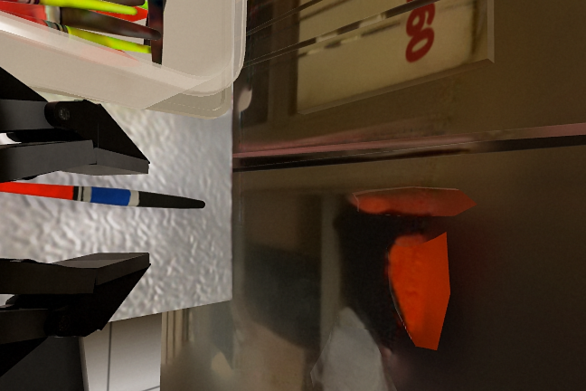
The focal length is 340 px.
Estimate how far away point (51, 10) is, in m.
0.150
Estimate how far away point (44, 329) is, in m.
0.099
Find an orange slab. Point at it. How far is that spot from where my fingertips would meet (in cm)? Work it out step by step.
Where the fingertips would meet: pixel (122, 213), depth ≈ 15.6 cm
Orange slab: pixel (414, 271), depth ≈ 34.1 cm
Ahead = object depth − fingertip depth = 34.1 − 15.6 = 18.5 cm
Right of the fingertips ≈ 20.7 cm
Down from the fingertips ≈ 6.9 cm
Distance = √(ahead² + right² + down²) = √(18.5² + 20.7² + 6.9²) = 28.6 cm
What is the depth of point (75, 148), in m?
0.109
